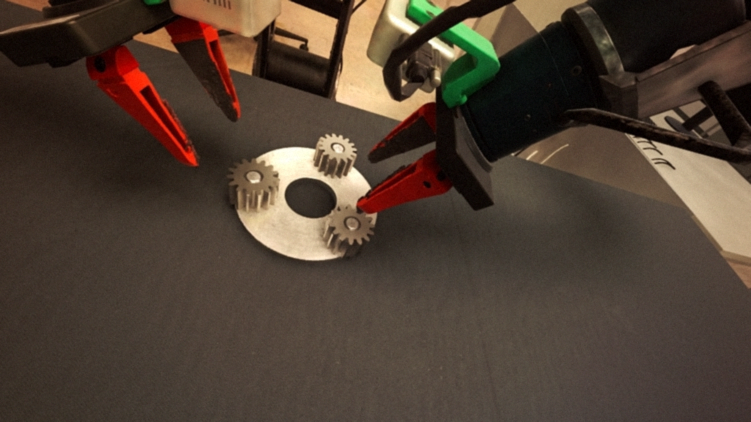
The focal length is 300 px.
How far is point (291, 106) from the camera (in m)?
0.375
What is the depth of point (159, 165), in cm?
26.6
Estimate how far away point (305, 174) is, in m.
0.307
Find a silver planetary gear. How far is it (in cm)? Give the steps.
Location: (345, 163)
Endpoints: (328, 174), (341, 135)
Apparent span = √((341 − 328)² + (174 − 135)²) = 41 px
Real span ≈ 4.4 cm
Distance = focal length × real span ÷ apparent span = 300 × 4.4 ÷ 41 = 32.2 cm
